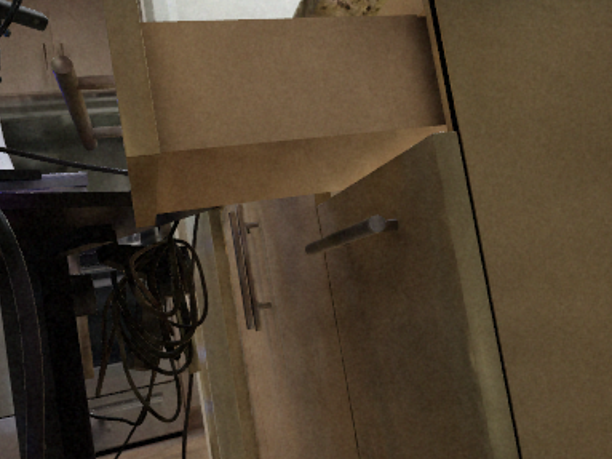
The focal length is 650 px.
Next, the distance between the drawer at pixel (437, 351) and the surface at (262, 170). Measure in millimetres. 186 mm.
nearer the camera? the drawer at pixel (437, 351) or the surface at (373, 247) The drawer at pixel (437, 351).
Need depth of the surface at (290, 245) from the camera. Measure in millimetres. 843 mm.
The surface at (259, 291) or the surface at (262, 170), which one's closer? The surface at (262, 170).
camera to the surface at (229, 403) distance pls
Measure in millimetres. 1473 mm.
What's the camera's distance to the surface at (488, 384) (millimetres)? 385 mm.
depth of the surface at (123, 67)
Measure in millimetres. 360 mm.
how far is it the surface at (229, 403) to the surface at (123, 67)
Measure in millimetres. 1212 mm.
